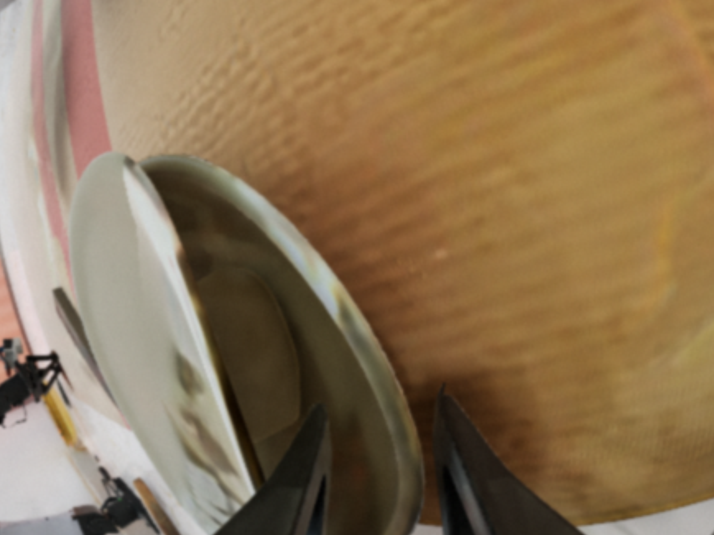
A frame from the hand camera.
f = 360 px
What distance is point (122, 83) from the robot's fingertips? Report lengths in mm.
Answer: Approximately 207 mm.
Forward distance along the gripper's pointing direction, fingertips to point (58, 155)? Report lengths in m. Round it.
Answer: 0.20 m ahead.
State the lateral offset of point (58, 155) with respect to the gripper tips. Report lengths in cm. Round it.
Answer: My estimate is 30 cm left.
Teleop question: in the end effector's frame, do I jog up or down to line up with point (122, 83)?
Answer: It's up in the gripper's frame.
